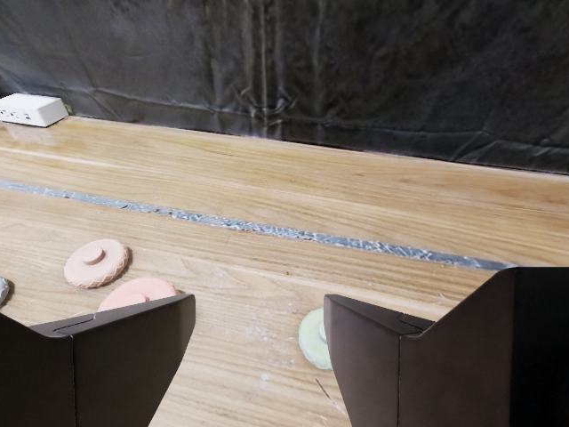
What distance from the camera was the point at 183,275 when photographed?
0.38 metres

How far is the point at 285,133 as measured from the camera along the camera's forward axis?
2.056 ft

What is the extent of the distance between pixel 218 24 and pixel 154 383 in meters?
0.58

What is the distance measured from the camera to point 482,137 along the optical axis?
53.8 cm

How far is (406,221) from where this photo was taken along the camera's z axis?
0.46 m

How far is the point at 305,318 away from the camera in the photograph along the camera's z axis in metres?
0.32

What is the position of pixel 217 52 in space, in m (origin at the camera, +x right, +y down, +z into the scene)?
(-0.125, -0.297, 0.539)

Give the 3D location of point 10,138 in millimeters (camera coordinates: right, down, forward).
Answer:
(-620, -170, 653)

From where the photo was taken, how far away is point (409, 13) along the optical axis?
17.05 inches

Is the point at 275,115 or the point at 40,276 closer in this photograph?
the point at 40,276

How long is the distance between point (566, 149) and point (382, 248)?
405 millimetres

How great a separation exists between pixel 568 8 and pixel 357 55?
0.894ft

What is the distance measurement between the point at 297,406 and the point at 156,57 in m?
0.63

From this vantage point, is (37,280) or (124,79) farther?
(124,79)

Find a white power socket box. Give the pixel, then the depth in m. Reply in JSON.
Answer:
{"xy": [13, 110], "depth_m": 0.674}

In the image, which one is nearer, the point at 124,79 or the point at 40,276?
the point at 40,276

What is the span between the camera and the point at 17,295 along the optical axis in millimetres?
359

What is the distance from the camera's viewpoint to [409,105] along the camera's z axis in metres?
0.53
